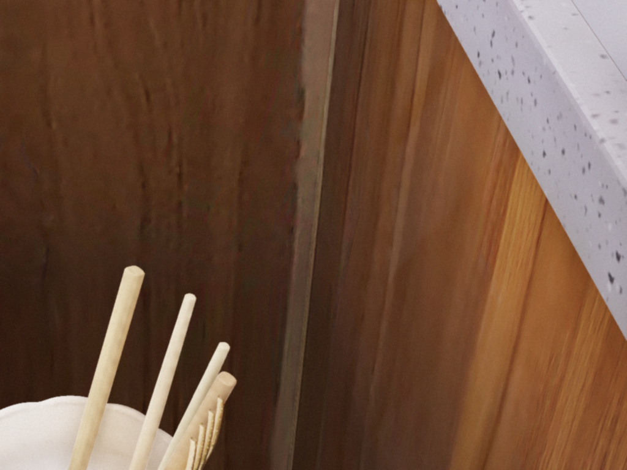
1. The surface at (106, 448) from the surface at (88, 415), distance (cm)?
2.2 cm.
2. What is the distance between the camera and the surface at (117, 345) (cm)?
51.6 cm.
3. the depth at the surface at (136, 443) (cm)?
53.9 cm.
